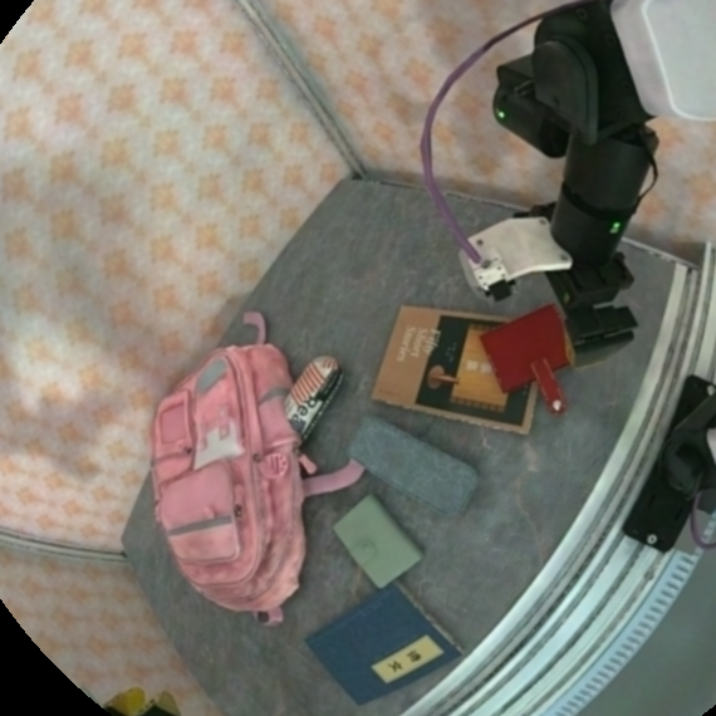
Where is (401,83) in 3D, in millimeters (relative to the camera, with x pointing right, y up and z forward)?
(54, 440, 416)

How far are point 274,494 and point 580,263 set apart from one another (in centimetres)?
44.1

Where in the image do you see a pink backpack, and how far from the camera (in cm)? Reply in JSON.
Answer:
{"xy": [229, 477], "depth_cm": 42.7}

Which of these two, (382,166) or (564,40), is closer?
(564,40)

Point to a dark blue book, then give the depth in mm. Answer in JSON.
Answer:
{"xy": [379, 633], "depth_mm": 328}

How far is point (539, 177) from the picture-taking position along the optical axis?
430 millimetres

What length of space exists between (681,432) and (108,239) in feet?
2.57

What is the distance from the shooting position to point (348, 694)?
30.6cm

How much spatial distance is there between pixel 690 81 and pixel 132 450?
0.92 meters

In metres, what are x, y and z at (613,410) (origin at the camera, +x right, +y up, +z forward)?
(0.283, -0.068, 0.302)

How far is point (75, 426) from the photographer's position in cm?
52.6

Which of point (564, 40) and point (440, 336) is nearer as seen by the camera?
point (564, 40)

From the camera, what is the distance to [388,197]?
60.4 cm

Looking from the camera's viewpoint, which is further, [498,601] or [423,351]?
[423,351]

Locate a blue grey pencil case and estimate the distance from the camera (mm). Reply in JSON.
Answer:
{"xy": [426, 462], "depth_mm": 362}

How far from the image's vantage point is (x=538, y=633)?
0.838 feet

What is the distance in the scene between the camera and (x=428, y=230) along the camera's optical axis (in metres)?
0.53

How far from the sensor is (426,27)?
0.29m

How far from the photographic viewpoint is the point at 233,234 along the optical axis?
0.62m

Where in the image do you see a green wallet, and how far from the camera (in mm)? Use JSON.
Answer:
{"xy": [383, 548], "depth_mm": 369}

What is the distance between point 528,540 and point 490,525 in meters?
0.05
